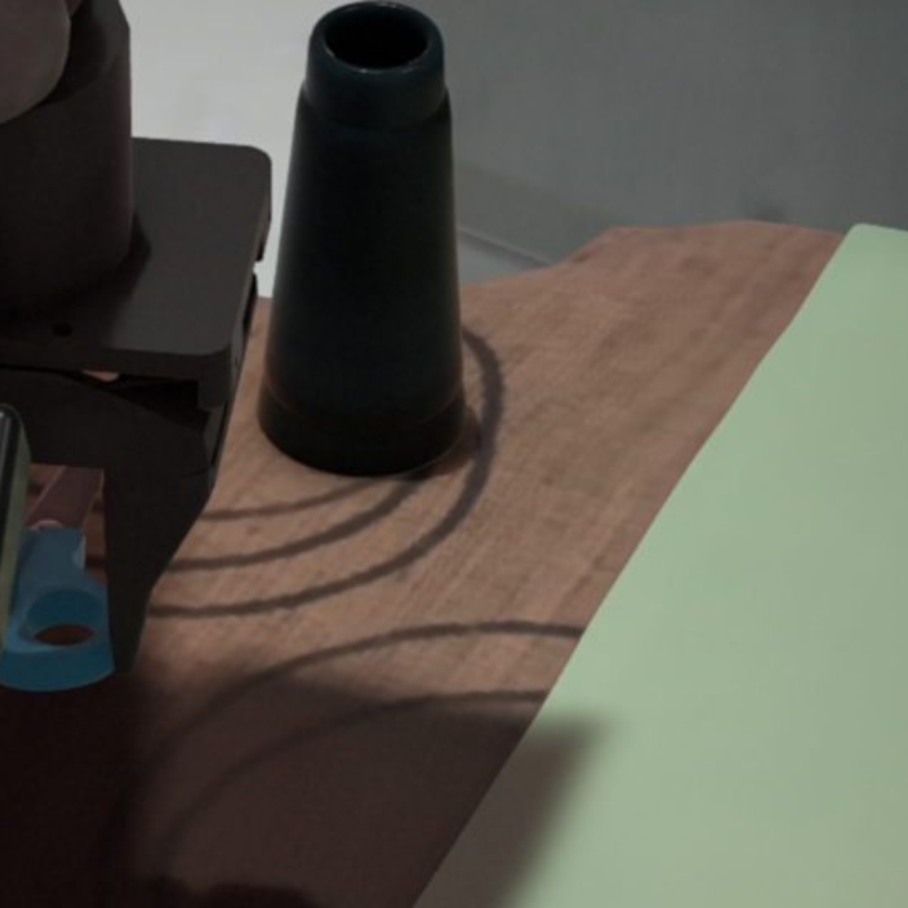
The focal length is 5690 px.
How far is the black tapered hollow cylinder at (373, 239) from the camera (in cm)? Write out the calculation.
Real size ≈ 3.9 cm
Endpoints: (278, 239), (457, 239)
Apparent size = 457 − 278 = 179 px
Depth = focal length × real size / apparent size = 5690 × 3.9 / 179 = 124.0 cm
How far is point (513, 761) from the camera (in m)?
1.20
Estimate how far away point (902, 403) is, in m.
1.29
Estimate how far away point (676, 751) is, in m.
1.20
